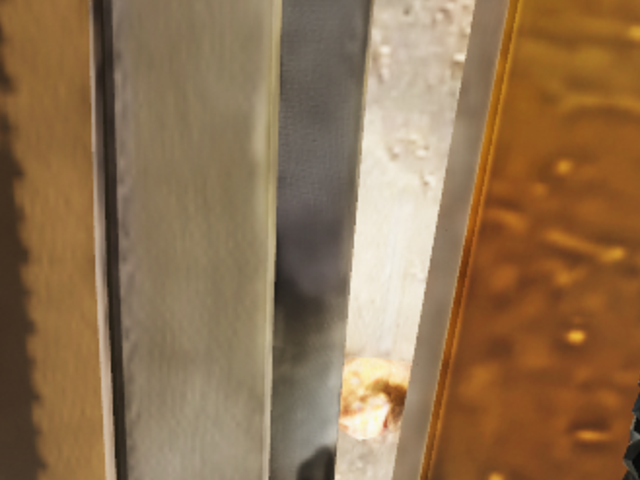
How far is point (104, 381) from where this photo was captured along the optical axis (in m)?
0.160

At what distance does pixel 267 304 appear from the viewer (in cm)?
15.3

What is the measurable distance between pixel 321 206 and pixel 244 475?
1.078ft

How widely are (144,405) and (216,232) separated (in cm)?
2.5

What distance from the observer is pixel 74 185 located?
0.145 m

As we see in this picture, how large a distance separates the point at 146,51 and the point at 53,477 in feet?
0.186

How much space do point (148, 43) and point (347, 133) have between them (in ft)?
1.127

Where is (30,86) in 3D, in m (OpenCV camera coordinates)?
(-0.028, -0.015, 0.139)

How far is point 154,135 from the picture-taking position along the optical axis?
0.141 meters

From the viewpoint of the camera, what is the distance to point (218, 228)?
5.81 inches

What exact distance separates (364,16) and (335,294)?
4.21 inches

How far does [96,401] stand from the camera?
0.528 ft

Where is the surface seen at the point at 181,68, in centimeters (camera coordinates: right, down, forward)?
(-1.3, -1.6, 13.7)

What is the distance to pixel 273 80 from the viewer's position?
5.46 inches

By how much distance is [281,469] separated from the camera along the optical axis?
561mm

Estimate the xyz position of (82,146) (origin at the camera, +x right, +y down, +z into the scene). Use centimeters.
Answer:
(-2.3, -0.9, 14.3)

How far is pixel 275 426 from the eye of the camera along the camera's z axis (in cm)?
54.8
